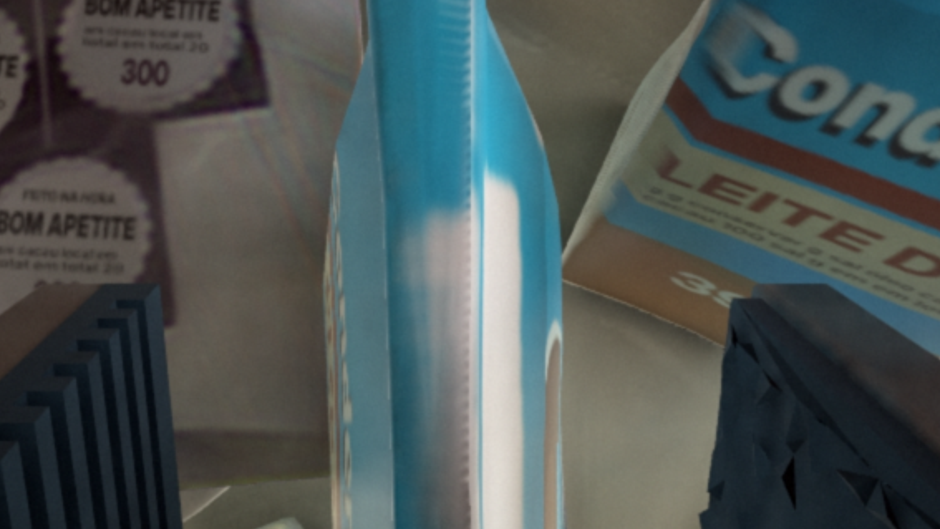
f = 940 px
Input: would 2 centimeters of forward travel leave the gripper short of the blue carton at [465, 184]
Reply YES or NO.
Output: NO
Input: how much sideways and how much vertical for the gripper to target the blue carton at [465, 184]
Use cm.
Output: right by 0.2 centimeters and up by 1.8 centimeters
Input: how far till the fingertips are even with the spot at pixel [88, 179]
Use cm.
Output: 11.1 centimeters
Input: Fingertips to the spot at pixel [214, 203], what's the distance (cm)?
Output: 11.6 centimeters
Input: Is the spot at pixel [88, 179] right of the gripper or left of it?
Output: left
